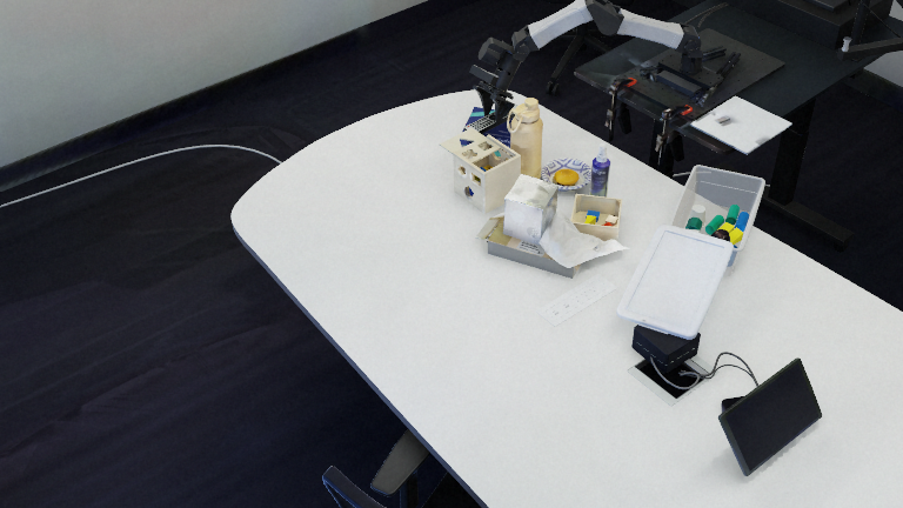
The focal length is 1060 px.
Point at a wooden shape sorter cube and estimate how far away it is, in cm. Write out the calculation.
Position in the image: (509, 173)
Edge pixels: (457, 194), (494, 138)
Apparent size = sqrt((494 - 457)**2 + (194 - 138)**2) = 67 px
Actual size ~ 19.5 cm
Distance = focal length * actual size / apparent size = 1060 * 19.5 / 67 = 308.5 cm
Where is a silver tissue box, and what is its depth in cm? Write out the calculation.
Position in the image: (526, 198)
Edge pixels: (519, 239), (538, 178)
Apparent size = sqrt((538 - 519)**2 + (239 - 178)**2) = 64 px
Actual size ~ 17.1 cm
Distance = focal length * actual size / apparent size = 1060 * 17.1 / 64 = 283.2 cm
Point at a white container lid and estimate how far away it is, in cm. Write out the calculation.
Position in the image: (667, 266)
Edge pixels: (638, 264), (714, 296)
Apparent size = sqrt((714 - 638)**2 + (296 - 264)**2) = 82 px
Actual size ~ 20.8 cm
Distance = focal length * actual size / apparent size = 1060 * 20.8 / 82 = 268.9 cm
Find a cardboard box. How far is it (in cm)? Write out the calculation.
Position in the image: (530, 256)
Edge pixels: (483, 226), (562, 276)
Apparent size = sqrt((562 - 483)**2 + (276 - 226)**2) = 93 px
Actual size ~ 26.7 cm
Distance = focal length * actual size / apparent size = 1060 * 26.7 / 93 = 304.3 cm
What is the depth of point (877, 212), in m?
4.176
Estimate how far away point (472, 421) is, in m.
2.454
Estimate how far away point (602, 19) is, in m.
3.033
